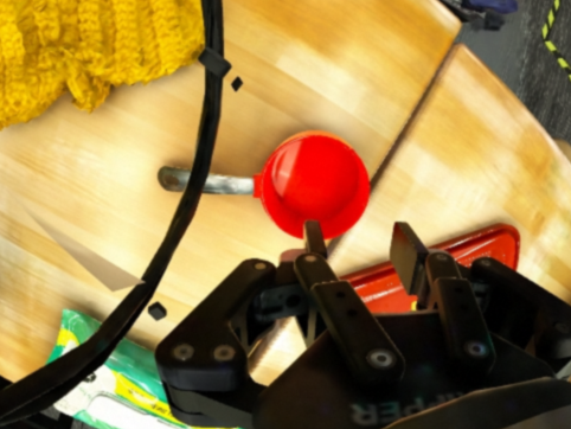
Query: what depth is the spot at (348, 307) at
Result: It's 9.0 cm away.
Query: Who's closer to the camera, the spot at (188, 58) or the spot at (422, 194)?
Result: The spot at (188, 58) is closer.
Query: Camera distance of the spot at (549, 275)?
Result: Maybe 36.2 cm.
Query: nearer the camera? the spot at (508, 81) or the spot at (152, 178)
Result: Should be the spot at (152, 178).
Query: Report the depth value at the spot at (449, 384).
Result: Looks like 6.9 cm.
